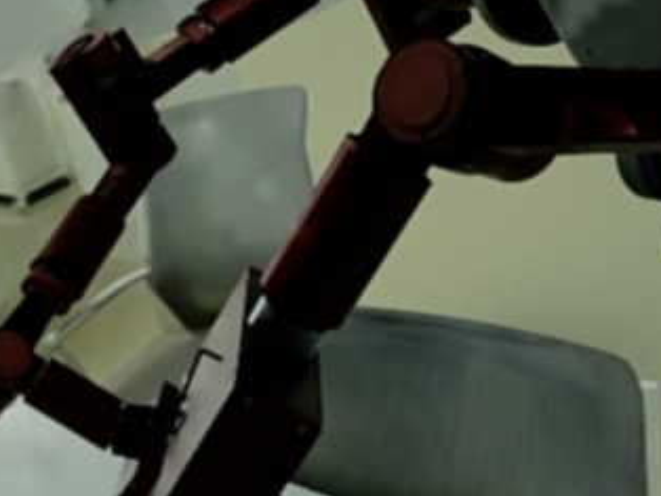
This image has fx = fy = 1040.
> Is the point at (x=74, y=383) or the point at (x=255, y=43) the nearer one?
point at (x=74, y=383)
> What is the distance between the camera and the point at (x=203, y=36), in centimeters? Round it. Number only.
112
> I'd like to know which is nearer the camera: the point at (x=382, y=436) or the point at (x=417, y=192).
point at (x=417, y=192)
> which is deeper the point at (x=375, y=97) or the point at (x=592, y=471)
point at (x=592, y=471)
